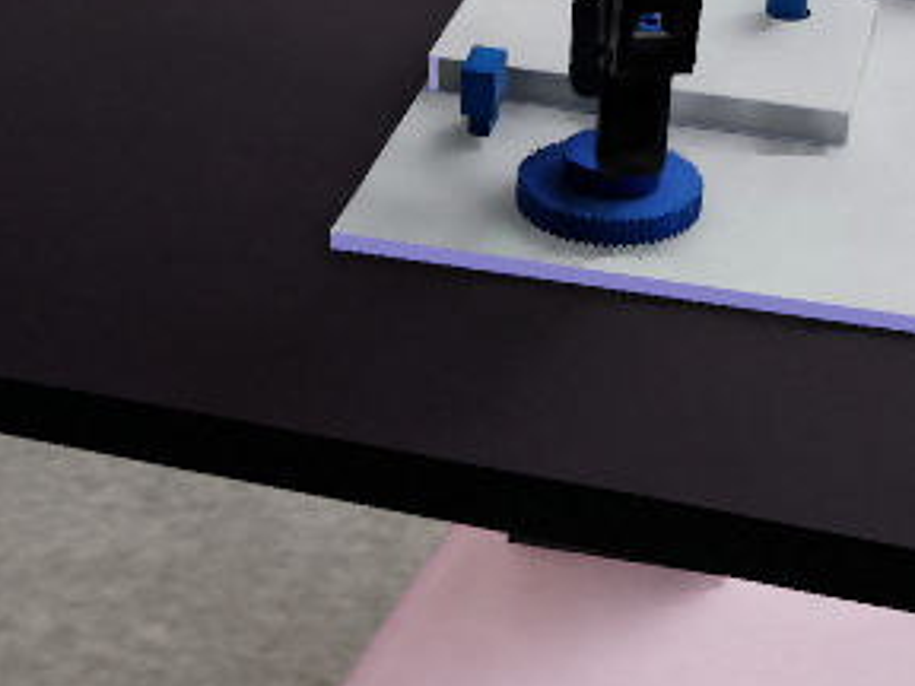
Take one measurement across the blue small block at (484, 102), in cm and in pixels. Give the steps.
Real size ≈ 3.0 cm
Edge pixels: (484, 47), (484, 135)
Size in the image = 135 - 47 = 88 px
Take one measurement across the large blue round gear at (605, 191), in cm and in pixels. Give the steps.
Real size ≈ 6.2 cm
Edge pixels: (518, 171), (698, 214)
Size in the image = √((698 - 518)² + (214 - 171)²) = 185 px
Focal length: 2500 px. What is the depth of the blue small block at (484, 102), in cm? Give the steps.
Distance = focal length · real size / size in the image = 2500 · 3.0 / 88 = 85.2 cm
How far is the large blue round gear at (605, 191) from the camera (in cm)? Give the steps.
Distance = focal length · real size / size in the image = 2500 · 6.2 / 185 = 83.8 cm
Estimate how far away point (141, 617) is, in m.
1.978
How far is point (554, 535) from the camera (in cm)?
71.8
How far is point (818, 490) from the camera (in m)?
0.710
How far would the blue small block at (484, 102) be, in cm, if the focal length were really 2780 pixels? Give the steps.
Distance = focal length · real size / size in the image = 2780 · 3.0 / 88 = 94.8 cm
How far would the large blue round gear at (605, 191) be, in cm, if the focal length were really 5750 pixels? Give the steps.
Distance = focal length · real size / size in the image = 5750 · 6.2 / 185 = 192.7 cm
